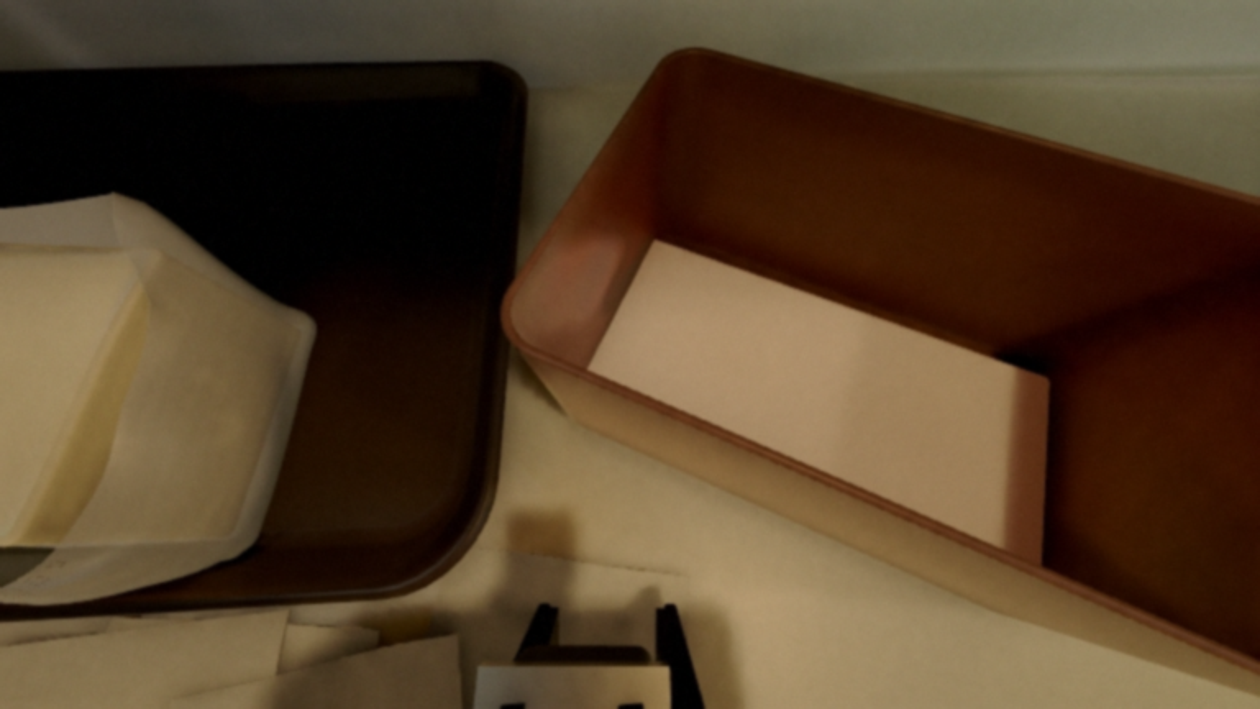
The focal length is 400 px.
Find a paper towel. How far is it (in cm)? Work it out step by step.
Position in the image: (312, 639)
Edges: (282, 649), (373, 649)
Apparent span = 373 - 282 = 91 px
True span ≈ 3.5 cm
Distance = focal length · true span / apparent span = 400 · 3.5 / 91 = 15.4 cm
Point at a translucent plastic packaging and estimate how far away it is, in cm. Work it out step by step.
Position in the image: (200, 445)
Edges: (158, 212), (158, 582)
Apparent span = 582 - 212 = 370 px
True span ≈ 12.1 cm
Distance = focal length · true span / apparent span = 400 · 12.1 / 370 = 13.1 cm
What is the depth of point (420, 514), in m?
0.170
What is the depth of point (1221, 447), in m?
0.121
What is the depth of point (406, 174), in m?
0.244
